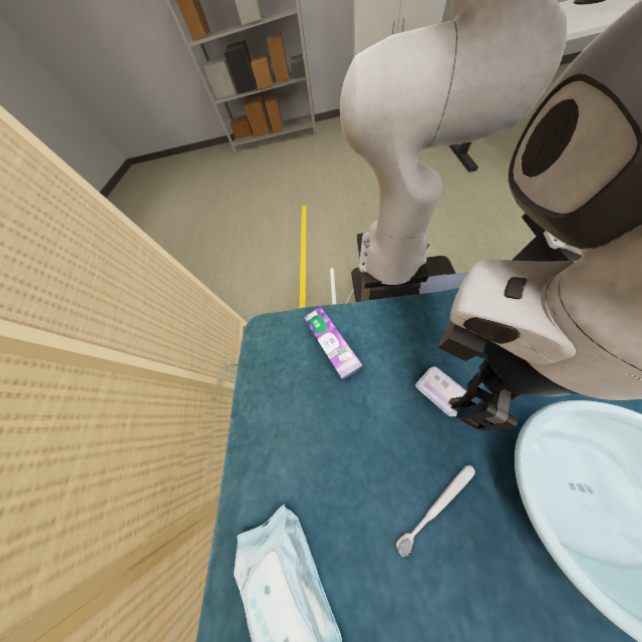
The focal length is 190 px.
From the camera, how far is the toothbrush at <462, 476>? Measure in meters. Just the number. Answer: 0.336
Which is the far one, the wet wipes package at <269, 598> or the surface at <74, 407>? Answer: surface at <74, 407>
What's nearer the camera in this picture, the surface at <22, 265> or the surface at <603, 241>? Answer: surface at <603, 241>
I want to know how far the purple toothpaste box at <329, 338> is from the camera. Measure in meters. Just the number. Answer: 0.454
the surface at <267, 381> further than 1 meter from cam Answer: nope
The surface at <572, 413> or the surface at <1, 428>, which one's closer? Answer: surface at <572, 413>
